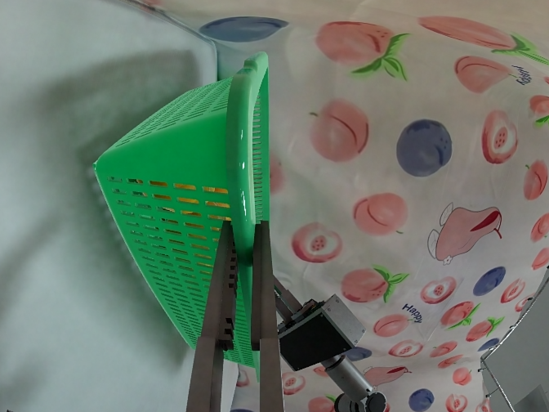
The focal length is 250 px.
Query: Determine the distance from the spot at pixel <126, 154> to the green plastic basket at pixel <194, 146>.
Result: roughly 4.4 cm
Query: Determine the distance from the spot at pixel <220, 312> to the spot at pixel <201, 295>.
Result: roughly 10.4 cm
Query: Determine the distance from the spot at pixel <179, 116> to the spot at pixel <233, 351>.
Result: roughly 23.5 cm
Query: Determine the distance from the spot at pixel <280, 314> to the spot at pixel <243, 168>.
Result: roughly 36.6 cm
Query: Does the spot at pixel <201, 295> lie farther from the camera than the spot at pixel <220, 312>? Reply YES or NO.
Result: YES.
